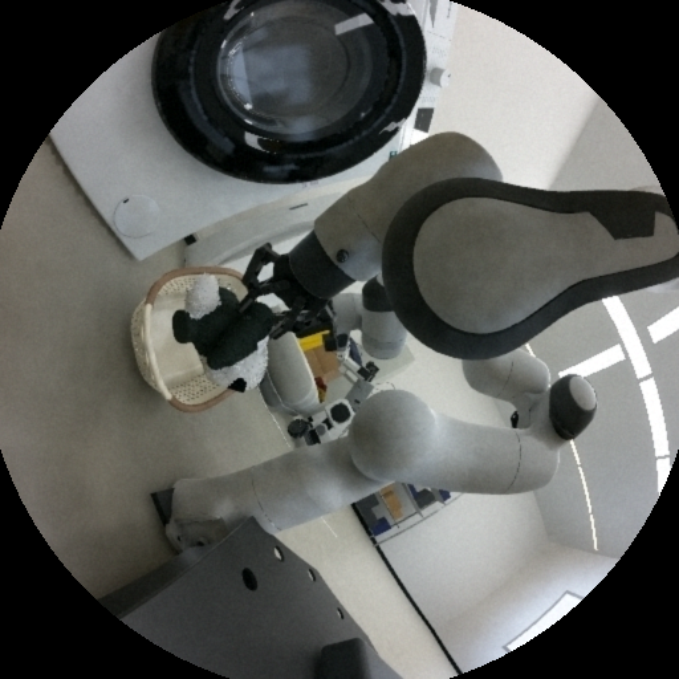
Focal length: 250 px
What's the range from the camera to the washing machine filter cover at (131, 220)? (Unit: mm) Just the number. 313
I'd like to know the distance between pixel (399, 158) and the washing machine filter cover at (131, 220). (Unit: mm) Just the number. 480
In terms of depth, which comes first from the camera: pixel (487, 276) or pixel (85, 439)? pixel (487, 276)
Find the real distance, not the image one, between pixel (487, 276) and pixel (330, 146). (Unit: mm) Just the number. 429
Let me know the depth of pixel (330, 146). (Unit: mm) Just the number. 354
